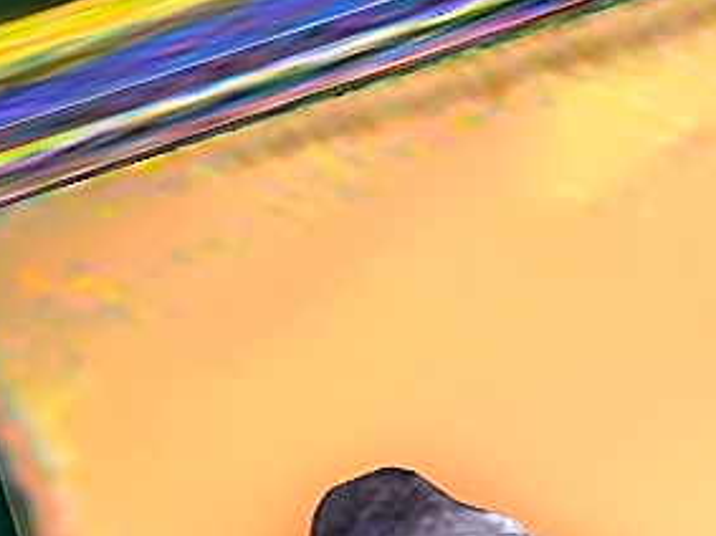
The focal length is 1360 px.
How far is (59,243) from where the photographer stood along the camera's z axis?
0.934ft

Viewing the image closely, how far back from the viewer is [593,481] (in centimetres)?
25.1

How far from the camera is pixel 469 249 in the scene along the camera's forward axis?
0.920 feet

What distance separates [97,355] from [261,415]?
35 millimetres

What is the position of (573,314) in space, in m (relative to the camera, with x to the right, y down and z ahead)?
(0.043, 0.009, 0.271)

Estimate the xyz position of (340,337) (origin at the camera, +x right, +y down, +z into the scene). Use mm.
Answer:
(-3, 14, 270)

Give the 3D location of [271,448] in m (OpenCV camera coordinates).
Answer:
(-0.016, 0.034, 0.257)

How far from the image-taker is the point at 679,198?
285 mm

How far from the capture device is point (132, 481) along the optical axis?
255 mm

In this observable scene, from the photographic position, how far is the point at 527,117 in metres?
0.30

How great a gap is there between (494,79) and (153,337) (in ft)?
0.32

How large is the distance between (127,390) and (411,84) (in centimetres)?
9.4

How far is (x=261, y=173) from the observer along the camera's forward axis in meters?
0.29

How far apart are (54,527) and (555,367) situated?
98 mm

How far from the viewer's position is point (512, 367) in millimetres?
265

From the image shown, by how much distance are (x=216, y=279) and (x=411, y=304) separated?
0.131ft

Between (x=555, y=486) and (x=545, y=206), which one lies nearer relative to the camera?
(x=555, y=486)

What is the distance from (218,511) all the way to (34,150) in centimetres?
9.7

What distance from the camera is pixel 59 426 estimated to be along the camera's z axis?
26.2 cm
